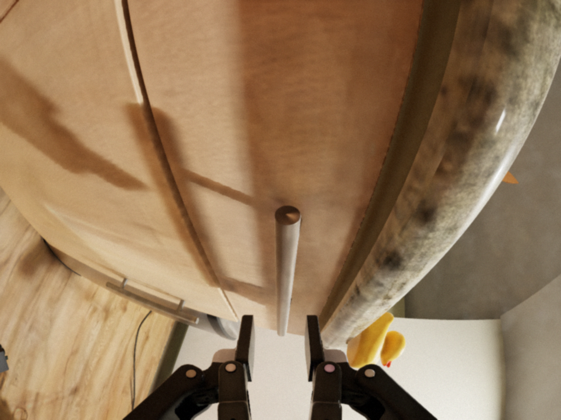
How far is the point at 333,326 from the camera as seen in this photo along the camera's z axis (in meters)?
0.209

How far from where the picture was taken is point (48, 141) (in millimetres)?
136

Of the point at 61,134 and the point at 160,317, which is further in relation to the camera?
the point at 160,317

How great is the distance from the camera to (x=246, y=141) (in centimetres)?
10.9

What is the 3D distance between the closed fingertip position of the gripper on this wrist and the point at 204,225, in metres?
0.088

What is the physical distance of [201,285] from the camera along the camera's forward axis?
269mm

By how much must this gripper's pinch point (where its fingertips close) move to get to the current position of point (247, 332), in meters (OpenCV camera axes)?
(-0.018, -0.006, -0.020)

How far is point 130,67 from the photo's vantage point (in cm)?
8.6

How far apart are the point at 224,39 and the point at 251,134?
4.4cm

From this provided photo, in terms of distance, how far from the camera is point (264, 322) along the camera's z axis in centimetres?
33.9

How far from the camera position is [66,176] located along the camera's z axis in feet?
0.552

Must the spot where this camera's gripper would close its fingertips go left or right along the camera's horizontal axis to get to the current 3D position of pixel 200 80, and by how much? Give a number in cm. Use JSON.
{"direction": "left", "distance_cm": 3.3}

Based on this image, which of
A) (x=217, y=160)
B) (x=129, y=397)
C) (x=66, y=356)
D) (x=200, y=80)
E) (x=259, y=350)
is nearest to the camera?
(x=200, y=80)

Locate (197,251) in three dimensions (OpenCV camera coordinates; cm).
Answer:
(-7.2, 3.6, 20.2)

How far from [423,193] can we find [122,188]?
0.189 m

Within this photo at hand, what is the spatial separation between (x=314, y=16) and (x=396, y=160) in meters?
0.070

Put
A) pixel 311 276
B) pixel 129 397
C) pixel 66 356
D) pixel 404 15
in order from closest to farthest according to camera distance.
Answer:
pixel 404 15 → pixel 311 276 → pixel 66 356 → pixel 129 397

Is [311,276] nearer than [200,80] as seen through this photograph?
No

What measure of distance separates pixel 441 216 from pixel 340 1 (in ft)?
0.272

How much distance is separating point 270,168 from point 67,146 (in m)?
0.167

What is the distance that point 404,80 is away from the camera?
7.2 centimetres

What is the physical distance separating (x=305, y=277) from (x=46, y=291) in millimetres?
875

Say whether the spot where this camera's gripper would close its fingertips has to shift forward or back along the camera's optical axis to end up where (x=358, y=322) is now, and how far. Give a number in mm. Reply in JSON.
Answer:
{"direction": "forward", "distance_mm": 34}

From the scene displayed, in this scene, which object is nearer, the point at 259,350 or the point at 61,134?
the point at 61,134

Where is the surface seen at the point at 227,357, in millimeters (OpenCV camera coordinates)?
(-27, 75, 105)

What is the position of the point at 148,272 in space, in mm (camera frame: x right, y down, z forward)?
(-183, 87, 294)

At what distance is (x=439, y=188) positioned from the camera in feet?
0.231
